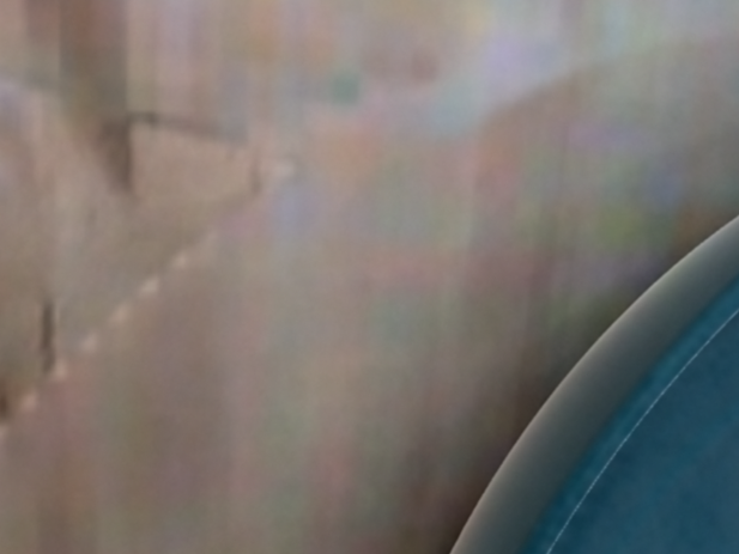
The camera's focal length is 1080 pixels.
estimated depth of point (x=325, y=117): 0.12 m
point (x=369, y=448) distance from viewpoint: 0.14 m
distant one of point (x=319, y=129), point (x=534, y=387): point (x=534, y=387)
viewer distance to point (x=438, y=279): 0.13 m
